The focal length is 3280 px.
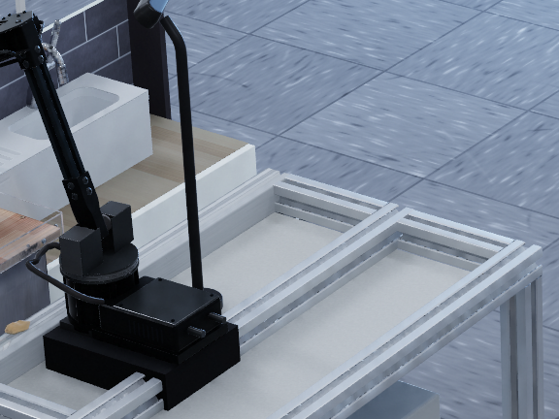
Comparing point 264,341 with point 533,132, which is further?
point 533,132

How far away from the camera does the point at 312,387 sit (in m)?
3.818

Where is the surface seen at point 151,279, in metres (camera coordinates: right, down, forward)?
(-0.154, 0.085, 3.952)

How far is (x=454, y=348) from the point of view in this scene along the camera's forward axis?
4899 mm

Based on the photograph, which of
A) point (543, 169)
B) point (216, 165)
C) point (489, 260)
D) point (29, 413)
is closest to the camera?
point (29, 413)

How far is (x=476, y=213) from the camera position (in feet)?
17.337

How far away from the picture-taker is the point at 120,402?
12.503 feet

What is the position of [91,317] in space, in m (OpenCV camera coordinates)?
(-0.225, 0.130, 3.928)

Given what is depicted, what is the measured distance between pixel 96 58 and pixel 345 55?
1336 mm

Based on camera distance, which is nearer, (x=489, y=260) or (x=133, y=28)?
(x=489, y=260)

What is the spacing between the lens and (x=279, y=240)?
4.238m

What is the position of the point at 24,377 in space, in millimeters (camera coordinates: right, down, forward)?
(-307, 203, 3954)

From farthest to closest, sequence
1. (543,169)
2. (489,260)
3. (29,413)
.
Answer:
(543,169) > (489,260) > (29,413)

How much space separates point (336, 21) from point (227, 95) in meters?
0.353

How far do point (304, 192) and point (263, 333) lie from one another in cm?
32.3

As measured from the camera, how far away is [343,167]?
5459 millimetres

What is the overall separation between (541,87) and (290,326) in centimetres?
175.5

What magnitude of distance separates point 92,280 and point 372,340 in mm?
355

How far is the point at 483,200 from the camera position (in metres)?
5.325

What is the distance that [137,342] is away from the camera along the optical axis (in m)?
3.884

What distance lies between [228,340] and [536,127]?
1.723m

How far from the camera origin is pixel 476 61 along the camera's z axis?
580.4cm

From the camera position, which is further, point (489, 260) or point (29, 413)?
point (489, 260)
